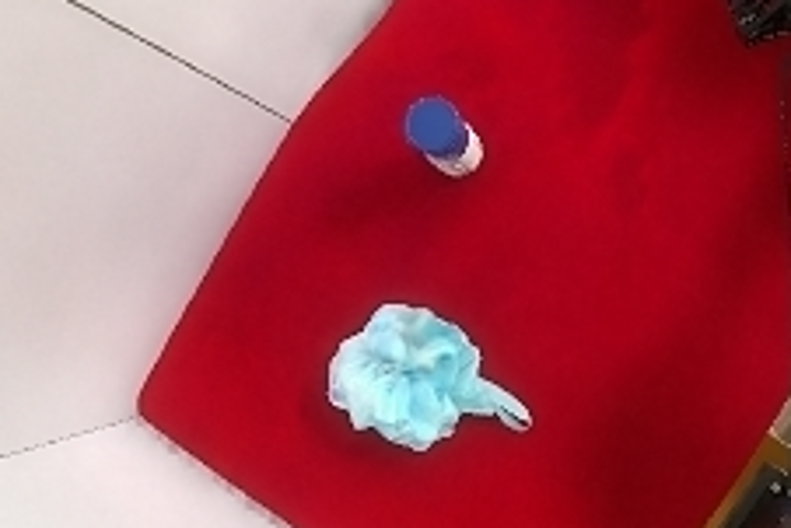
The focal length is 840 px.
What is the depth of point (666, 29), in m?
0.83
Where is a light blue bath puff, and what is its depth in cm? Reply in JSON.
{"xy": [428, 372], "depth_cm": 75.4}
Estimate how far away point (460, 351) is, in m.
0.77
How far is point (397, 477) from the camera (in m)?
0.87
